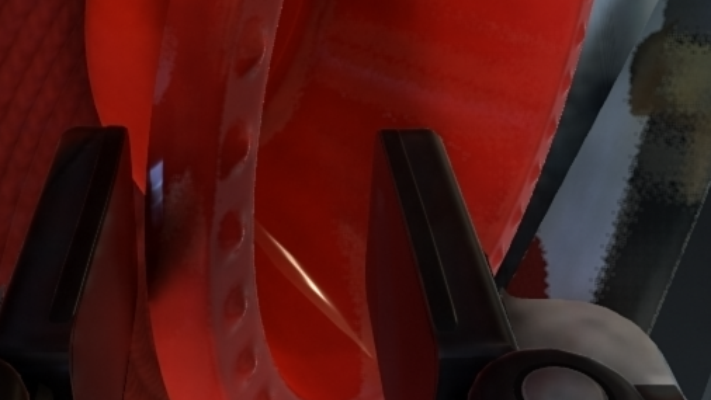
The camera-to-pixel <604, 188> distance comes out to 0.389m.
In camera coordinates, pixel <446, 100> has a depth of 0.215m.
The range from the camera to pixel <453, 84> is 0.215m.
